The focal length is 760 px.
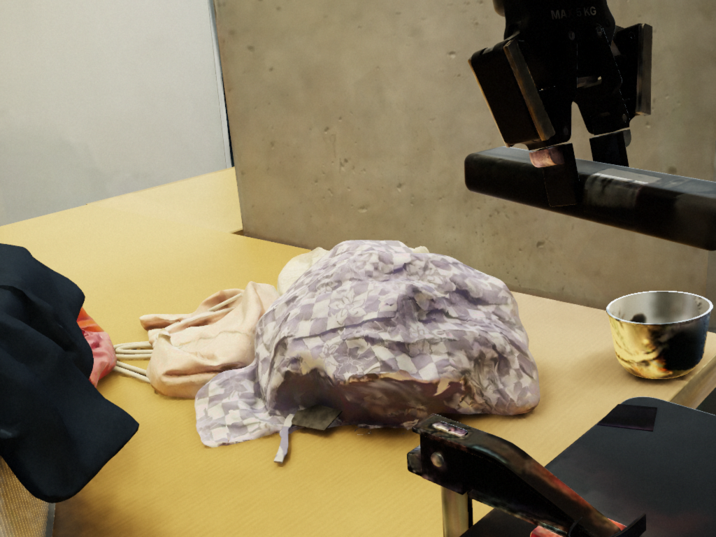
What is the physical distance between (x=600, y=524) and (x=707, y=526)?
71mm

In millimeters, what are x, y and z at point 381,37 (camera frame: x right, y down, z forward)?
(28, -281, 929)

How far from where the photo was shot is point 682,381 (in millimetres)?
660

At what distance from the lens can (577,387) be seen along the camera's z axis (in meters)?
0.67

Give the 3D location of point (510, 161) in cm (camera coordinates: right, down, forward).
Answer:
(10.4, -7.2, 51.8)

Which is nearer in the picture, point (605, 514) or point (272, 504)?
point (605, 514)

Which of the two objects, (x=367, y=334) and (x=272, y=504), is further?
(x=367, y=334)

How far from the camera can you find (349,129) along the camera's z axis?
39.79 inches

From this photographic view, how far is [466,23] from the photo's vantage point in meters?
0.84

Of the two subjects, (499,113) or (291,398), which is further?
(291,398)

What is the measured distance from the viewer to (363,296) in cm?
61.7

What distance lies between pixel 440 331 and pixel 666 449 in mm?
230

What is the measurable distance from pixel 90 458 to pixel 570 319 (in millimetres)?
523

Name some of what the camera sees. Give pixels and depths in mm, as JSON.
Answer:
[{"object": "checkered cloth", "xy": [388, 326], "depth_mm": 599}, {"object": "shiny metal cup", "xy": [668, 340], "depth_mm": 639}]

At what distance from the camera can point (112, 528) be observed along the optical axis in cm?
53.2

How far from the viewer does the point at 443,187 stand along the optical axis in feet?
3.05

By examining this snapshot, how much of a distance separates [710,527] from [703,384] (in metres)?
0.38

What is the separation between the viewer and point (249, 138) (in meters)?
1.16
